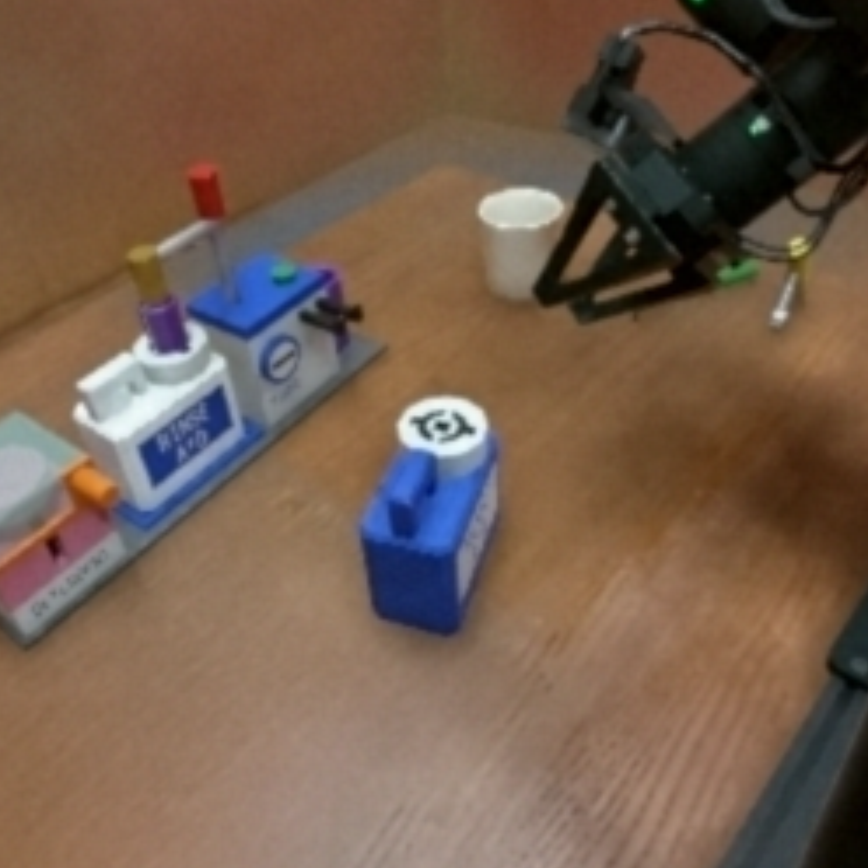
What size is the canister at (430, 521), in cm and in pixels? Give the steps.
Actual size ≈ 14.4 cm
Opposite edges: (394, 622), (472, 406)
Size in pixels = √((472 − 394)² + (622 − 406)²) = 230 px
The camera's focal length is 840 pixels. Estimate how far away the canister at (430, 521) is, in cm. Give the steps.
Distance from the camera = focal length × actual size ÷ size in pixels = 840 × 14.4 ÷ 230 = 52.6 cm
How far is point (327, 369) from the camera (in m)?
0.720
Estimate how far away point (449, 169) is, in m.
1.046
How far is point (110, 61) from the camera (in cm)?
81.4
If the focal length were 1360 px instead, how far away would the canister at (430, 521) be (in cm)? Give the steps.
Distance from the camera = focal length × actual size ÷ size in pixels = 1360 × 14.4 ÷ 230 = 85.1 cm
